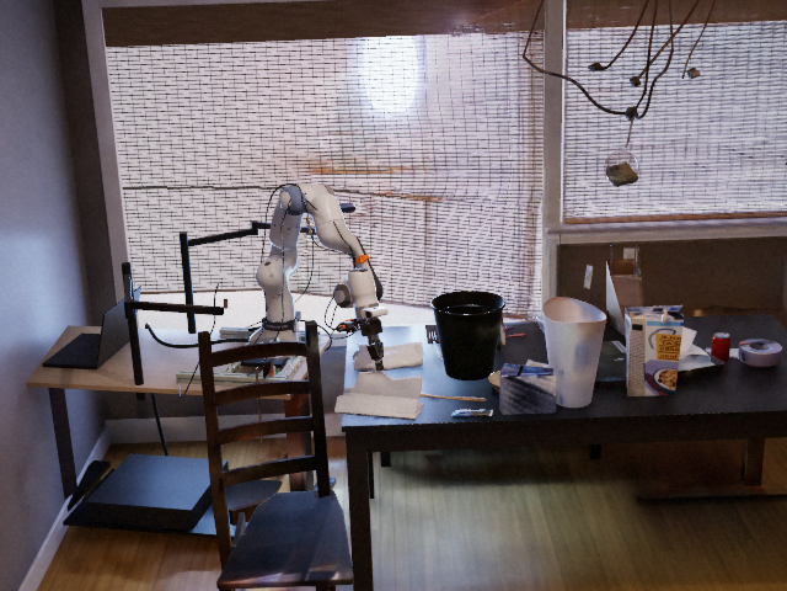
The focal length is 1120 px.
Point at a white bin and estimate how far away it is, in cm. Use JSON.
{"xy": [573, 330], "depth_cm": 369.0}
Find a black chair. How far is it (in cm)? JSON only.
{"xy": [316, 538], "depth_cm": 366.4}
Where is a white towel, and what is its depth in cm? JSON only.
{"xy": [385, 399], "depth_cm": 383.4}
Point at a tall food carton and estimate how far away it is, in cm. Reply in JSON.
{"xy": [660, 349], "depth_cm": 384.5}
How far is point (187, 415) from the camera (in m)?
5.386
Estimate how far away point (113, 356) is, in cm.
446.0
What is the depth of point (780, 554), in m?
4.306
